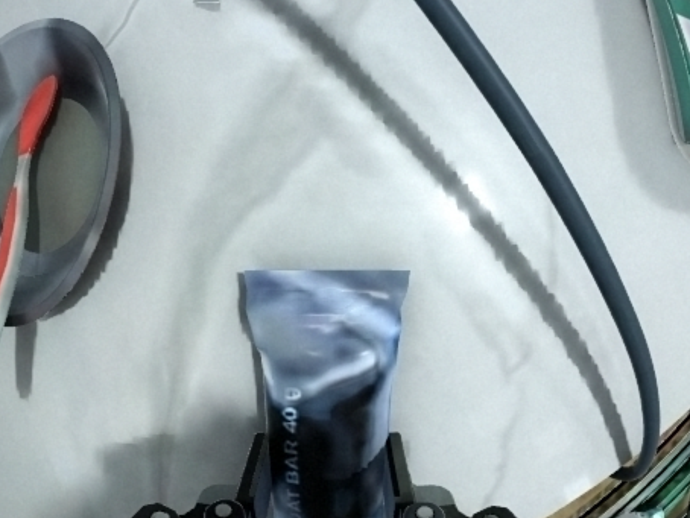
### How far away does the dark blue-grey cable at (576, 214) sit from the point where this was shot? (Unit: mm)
99 millimetres

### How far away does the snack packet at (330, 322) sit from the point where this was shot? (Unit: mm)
116 millimetres

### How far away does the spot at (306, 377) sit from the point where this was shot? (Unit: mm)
116 millimetres

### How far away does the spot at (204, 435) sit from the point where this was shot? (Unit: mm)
150 millimetres

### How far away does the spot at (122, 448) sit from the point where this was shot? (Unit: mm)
151 millimetres

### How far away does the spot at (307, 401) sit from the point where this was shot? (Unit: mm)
119 millimetres

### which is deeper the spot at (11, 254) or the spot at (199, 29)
the spot at (199, 29)

